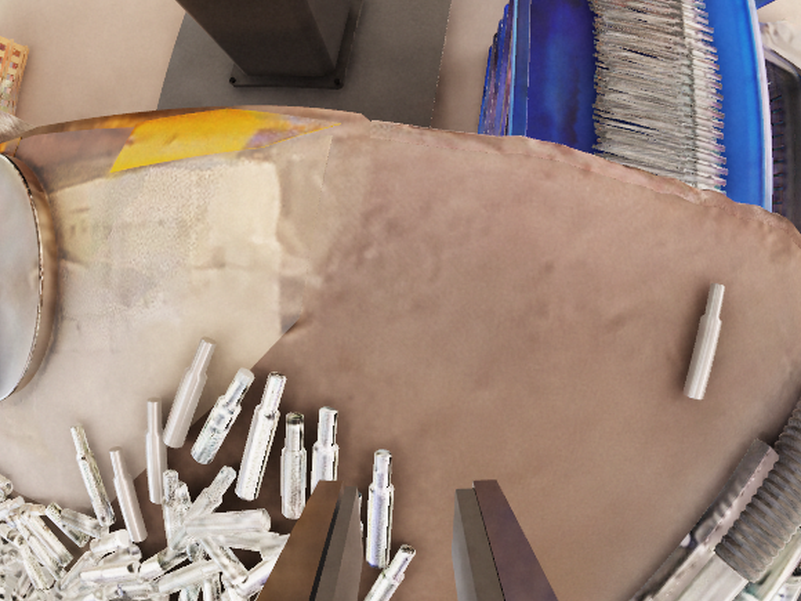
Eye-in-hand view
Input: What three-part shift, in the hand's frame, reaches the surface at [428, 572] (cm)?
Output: 0.9 cm to the right, 8.1 cm down, 7.9 cm forward
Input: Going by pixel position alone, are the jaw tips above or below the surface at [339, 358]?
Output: Below
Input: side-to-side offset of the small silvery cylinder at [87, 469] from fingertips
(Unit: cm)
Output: 14.2 cm to the left
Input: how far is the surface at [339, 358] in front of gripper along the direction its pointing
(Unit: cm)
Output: 8.1 cm
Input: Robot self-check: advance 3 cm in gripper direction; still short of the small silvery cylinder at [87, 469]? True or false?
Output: True
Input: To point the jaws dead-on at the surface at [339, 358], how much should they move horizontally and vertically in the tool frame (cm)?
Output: 2.4 cm to the left, 1.1 cm up
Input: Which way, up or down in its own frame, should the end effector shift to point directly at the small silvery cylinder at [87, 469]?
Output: Down
